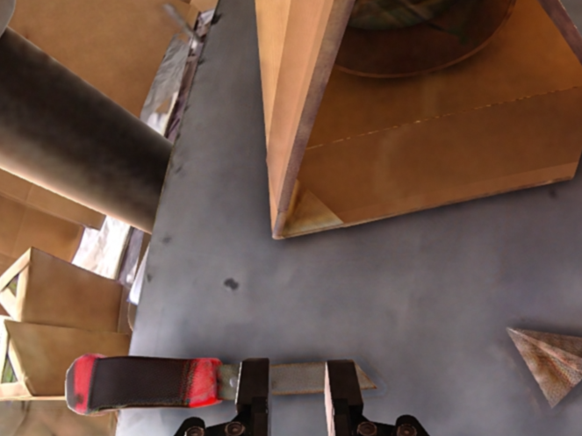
### how far away is the point at column 427, row 32 from the camera in this shot
Report lengths in cm.
24.6 centimeters

### Do you think the small cardboard offcut at pixel column 564, row 367 or the point at column 267, row 375 is closer to the camera?
The point at column 267, row 375

### What's the z-distance of the brown cardboard box at pixel column 392, row 62 from the camera, in cm?
24.4 centimeters

### What's the distance to the point at column 121, row 370 from the camera position, in cm?
24.6 centimeters

### what is distance of the point at column 144, row 13 to the camera
Report lengths in cm.
151.9 centimeters

### what is distance of the point at column 71, row 46 to the camera
Report lengths in cm.
139.8 centimeters

